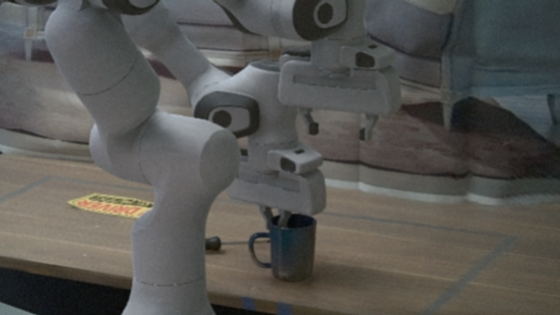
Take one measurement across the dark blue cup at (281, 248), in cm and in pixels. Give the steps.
Physical size ~ 11.5 cm
Endpoints: (248, 248), (315, 248)
Size in the image = 315 - 248 = 67 px
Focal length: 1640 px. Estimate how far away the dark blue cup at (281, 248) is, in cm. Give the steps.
Depth = focal length * physical size / size in the image = 1640 * 11.5 / 67 = 281.5 cm
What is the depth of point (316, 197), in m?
2.78
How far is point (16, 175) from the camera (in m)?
3.54
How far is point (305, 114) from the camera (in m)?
2.64
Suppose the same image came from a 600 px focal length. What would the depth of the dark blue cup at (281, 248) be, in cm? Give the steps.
Depth = focal length * physical size / size in the image = 600 * 11.5 / 67 = 103.0 cm
